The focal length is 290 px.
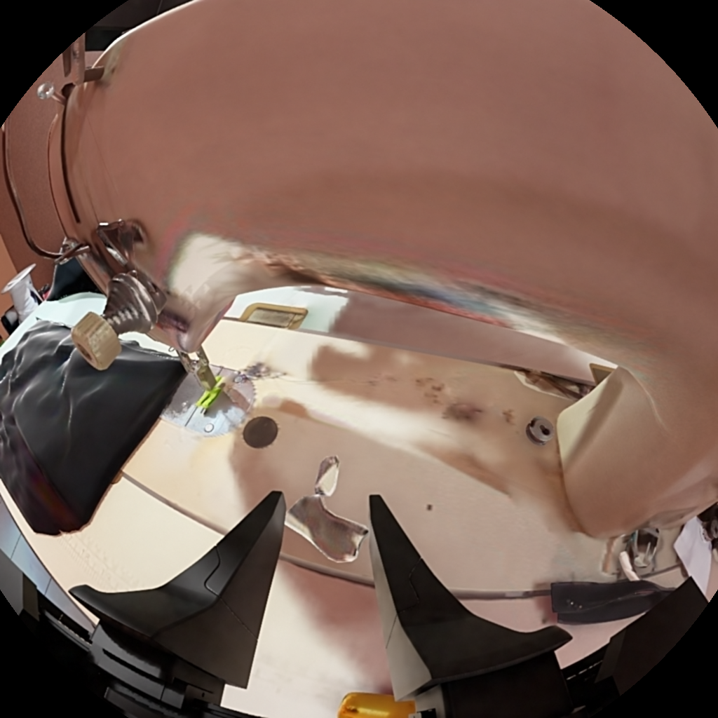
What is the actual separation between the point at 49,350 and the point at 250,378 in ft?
0.920

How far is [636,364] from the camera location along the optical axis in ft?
0.220

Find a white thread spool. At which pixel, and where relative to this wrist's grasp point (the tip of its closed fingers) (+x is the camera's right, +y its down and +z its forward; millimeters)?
(31, 303), offset (-754, -184, 269)

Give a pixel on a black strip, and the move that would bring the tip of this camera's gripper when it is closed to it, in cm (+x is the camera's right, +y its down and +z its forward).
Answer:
[576, 607], offset (13.6, 8.7, -1.0)

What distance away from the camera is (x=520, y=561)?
124mm

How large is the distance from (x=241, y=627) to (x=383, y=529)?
0.053 m

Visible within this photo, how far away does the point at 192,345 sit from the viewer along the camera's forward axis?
0.459 ft

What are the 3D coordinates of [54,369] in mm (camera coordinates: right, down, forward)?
(-330, 11, 195)

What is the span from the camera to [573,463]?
0.516 feet

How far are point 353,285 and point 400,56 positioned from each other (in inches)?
2.63

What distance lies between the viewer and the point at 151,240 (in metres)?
0.069

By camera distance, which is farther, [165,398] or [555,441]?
[165,398]

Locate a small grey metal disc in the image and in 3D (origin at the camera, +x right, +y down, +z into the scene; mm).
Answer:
[535, 432], at (124, 51, 177)

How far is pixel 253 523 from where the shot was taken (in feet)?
0.253

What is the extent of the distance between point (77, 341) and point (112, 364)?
0.185 metres

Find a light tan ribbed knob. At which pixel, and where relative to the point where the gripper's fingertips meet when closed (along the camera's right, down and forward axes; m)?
(97, 334), offset (-0.069, -0.061, -0.033)

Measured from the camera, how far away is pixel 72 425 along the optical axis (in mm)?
148

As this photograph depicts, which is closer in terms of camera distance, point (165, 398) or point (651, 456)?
point (651, 456)

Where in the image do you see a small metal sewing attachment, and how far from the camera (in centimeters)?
(630, 551), 10.6 centimeters

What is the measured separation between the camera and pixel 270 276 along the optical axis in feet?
0.297

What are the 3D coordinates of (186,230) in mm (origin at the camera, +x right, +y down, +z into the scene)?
(-47, -35, 66)

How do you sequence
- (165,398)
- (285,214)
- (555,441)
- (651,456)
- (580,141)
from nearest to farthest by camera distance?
(580,141) → (285,214) → (651,456) → (555,441) → (165,398)
